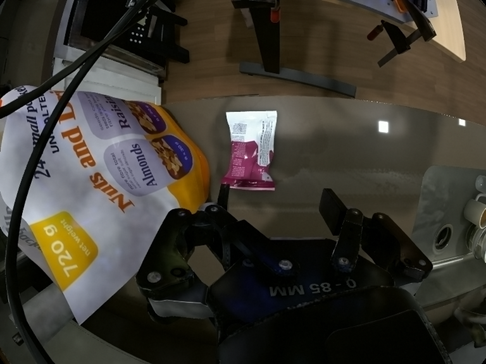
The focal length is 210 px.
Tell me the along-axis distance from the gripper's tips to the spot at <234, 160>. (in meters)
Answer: about 0.11 m
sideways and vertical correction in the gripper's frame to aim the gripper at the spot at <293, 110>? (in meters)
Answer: right: 0.05 m and up: 0.06 m
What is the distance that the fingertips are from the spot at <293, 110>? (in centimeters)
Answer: about 17 cm
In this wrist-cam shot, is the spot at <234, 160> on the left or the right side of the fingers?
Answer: left
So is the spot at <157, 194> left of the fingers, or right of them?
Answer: left
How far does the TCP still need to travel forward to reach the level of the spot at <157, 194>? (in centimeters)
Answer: about 3 cm
